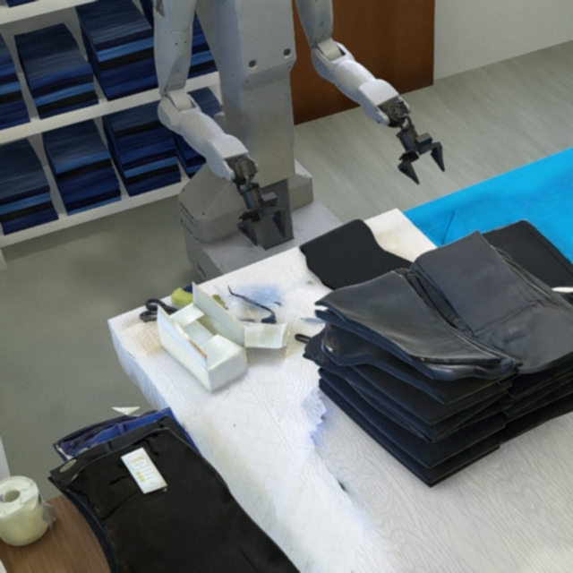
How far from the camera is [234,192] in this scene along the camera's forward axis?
11.819 ft

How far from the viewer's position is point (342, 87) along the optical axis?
319.3 cm

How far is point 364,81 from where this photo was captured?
3.124 m

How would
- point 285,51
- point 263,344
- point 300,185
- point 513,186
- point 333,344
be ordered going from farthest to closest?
1. point 300,185
2. point 285,51
3. point 513,186
4. point 263,344
5. point 333,344

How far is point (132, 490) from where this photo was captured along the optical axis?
2.007 meters

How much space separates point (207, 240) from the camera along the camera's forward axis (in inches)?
143.42

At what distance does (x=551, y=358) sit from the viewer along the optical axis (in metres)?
1.926

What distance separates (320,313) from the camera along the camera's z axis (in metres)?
2.148

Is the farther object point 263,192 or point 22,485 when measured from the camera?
point 263,192

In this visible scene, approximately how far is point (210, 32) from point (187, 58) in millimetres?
169

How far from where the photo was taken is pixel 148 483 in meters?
2.018

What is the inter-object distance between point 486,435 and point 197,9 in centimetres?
178.6

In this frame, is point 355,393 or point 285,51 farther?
point 285,51

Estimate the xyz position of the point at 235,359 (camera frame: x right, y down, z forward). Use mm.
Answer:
(-120, 172, 2358)

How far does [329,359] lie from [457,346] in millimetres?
342

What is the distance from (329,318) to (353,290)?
0.083 m

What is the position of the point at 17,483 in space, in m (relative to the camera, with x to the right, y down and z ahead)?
(-0.552, 0.405, 2.047)
